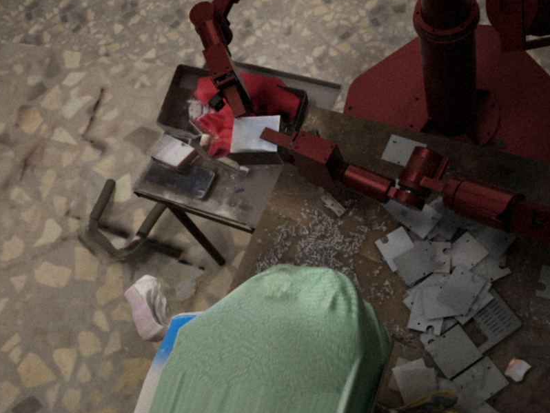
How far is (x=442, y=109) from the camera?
1.919m

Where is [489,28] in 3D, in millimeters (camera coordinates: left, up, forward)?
(-619, 513, 2157)

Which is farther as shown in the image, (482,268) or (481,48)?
(481,48)

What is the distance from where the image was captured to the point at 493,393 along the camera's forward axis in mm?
1283

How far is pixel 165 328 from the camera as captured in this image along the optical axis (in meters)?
1.146

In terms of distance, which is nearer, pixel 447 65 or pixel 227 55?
pixel 227 55

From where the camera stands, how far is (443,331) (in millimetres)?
1342

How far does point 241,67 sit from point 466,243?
0.781 m

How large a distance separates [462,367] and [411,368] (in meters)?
0.088

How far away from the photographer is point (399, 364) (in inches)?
52.83

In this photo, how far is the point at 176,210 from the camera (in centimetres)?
194.2

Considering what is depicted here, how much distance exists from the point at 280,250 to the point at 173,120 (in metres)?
0.527

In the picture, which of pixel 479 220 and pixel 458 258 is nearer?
pixel 479 220

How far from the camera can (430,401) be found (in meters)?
1.224

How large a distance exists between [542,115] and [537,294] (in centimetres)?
83.5

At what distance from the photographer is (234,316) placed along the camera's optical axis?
39.38 inches

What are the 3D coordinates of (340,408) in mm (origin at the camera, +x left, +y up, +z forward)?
(-83, -257, 943)
